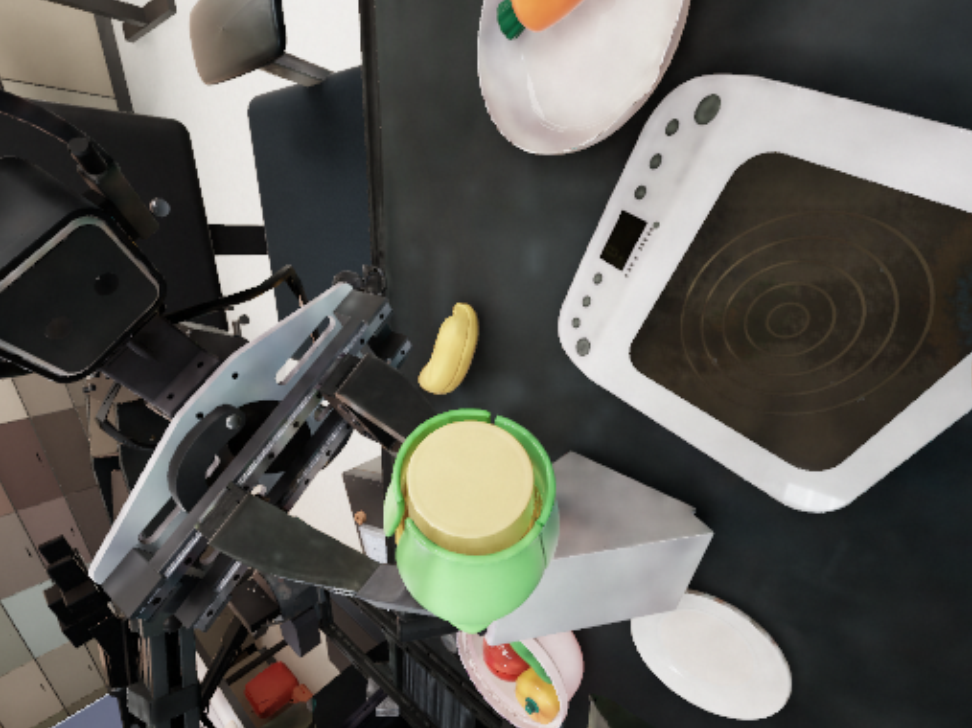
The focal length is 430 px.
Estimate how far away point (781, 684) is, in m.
0.274
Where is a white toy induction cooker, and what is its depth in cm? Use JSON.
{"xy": [869, 278], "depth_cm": 17.5}
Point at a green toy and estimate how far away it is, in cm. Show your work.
Pixel: (449, 594)
Endpoints: (400, 573), (540, 580)
Span in the image = sqrt((540 - 400)**2 + (580 - 573)**2) = 140 px
True span ~ 3.1 cm
Distance from the camera = focal length * true span / span in the image = 430 * 3.1 / 140 = 9.5 cm
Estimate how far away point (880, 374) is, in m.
0.181
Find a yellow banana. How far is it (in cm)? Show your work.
Pixel: (449, 376)
Endpoints: (435, 392), (472, 308)
Span in the image = sqrt((472 - 435)**2 + (392 - 308)**2) = 92 px
True span ~ 7.9 cm
Distance from the camera = focal length * true span / span in the image = 430 * 7.9 / 92 = 36.9 cm
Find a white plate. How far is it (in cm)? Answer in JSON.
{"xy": [740, 663], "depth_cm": 29.4}
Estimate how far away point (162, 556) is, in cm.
14.8
